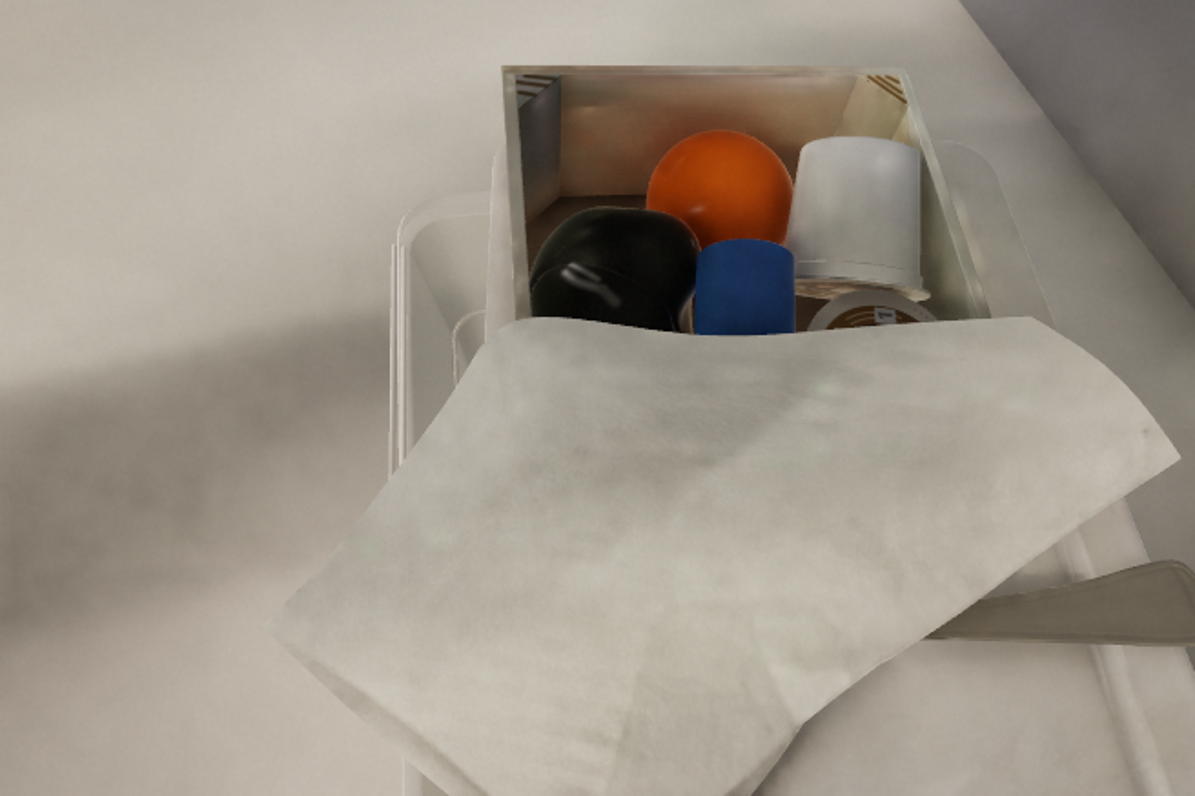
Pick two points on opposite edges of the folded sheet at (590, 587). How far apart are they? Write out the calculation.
Real size ~ 16.3 cm
Edges: (390, 744), (931, 322)
Size in pixels = sqrt((931 - 390)**2 + (744 - 322)**2) = 686 px
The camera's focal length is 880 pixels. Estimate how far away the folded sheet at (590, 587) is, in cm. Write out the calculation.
Distance = focal length * real size / size in pixels = 880 * 16.3 / 686 = 20.9 cm
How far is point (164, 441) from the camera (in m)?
0.39
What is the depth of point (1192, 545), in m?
0.41
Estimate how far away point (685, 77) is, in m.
0.28
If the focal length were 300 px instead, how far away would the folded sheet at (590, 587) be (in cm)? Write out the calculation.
Distance = focal length * real size / size in pixels = 300 * 16.3 / 686 = 7.1 cm
